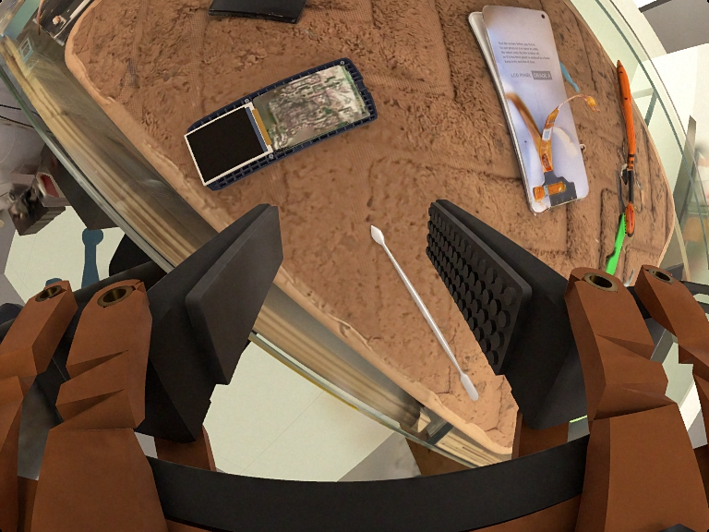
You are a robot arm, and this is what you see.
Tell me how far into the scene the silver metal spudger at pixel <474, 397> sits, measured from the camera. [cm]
22.3 centimetres

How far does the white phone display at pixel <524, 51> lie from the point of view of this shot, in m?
0.169 metres

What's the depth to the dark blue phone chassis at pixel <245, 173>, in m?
0.167 metres

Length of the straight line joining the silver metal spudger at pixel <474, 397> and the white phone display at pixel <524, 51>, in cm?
28.3 centimetres

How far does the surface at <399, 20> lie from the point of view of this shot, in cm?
16.5 centimetres

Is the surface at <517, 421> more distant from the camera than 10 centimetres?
No

